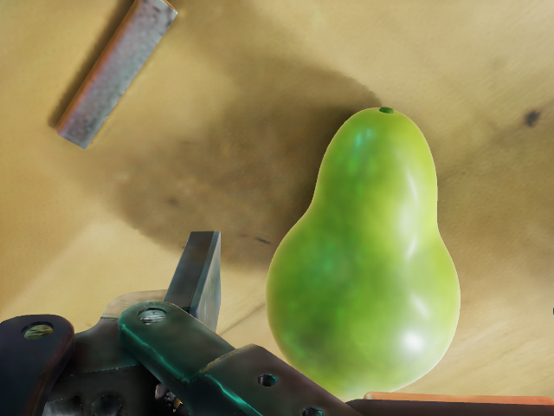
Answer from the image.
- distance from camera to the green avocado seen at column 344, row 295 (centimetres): 17.9
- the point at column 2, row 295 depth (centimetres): 25.8
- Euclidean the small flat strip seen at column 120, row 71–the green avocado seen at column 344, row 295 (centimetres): 9.3
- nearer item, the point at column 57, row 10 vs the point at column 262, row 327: point at column 57, row 10
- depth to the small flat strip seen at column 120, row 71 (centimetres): 18.6
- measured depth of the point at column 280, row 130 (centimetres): 20.3
